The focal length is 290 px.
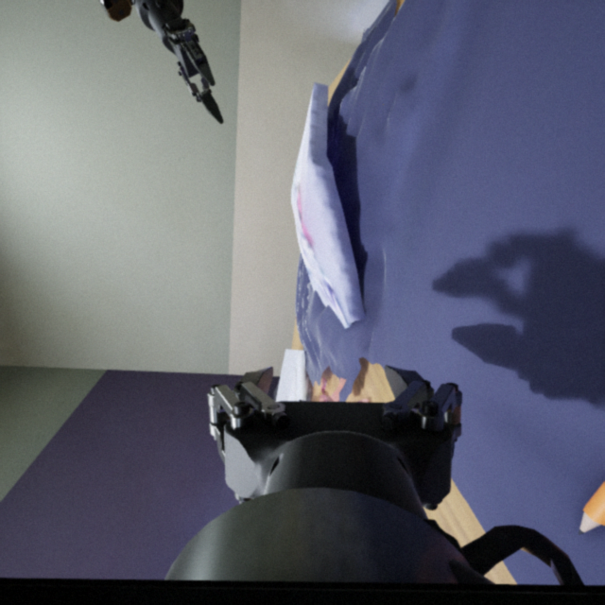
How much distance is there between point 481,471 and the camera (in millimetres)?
201

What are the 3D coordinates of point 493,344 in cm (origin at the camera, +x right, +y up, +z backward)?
(13.0, -2.9, -19.9)

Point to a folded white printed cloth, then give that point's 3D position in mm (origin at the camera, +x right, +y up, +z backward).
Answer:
(312,184), at (13, 155, -385)

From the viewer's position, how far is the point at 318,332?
535 millimetres

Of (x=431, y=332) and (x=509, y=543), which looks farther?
(x=431, y=332)

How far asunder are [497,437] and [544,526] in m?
0.05

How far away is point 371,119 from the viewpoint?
361mm

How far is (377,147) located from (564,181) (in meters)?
0.23

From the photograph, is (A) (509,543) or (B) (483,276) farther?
(B) (483,276)

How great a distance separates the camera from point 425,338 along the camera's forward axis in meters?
0.28

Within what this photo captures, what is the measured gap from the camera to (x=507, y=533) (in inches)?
2.93

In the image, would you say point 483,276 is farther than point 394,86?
No

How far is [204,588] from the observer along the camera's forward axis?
0.044 ft

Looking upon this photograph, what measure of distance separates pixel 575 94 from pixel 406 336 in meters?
0.22

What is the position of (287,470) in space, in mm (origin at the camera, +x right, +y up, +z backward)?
(-4, -48, -83)

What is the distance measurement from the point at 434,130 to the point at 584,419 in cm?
26.4

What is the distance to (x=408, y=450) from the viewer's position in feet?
0.34

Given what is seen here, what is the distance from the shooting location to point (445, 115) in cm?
27.1
